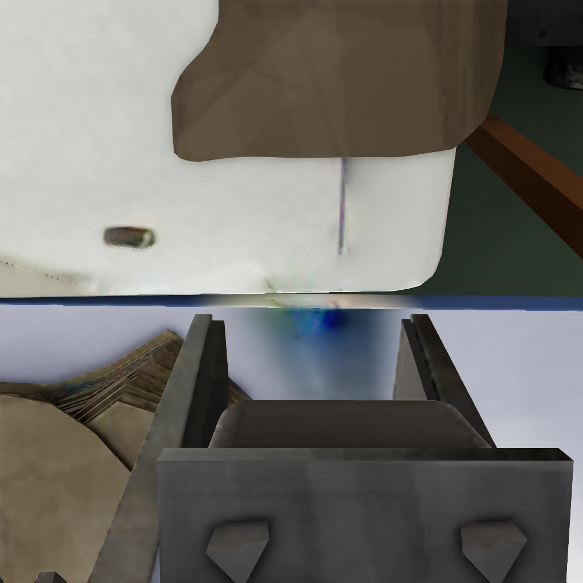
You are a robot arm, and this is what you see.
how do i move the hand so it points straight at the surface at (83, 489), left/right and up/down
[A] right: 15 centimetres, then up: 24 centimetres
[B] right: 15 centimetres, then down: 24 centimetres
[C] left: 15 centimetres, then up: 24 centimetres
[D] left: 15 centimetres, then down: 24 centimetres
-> D
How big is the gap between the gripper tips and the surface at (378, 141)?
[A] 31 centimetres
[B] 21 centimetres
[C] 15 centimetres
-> B
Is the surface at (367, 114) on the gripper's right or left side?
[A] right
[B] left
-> A
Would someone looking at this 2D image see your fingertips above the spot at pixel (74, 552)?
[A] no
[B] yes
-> B
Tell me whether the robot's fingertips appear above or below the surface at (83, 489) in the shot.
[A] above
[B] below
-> A
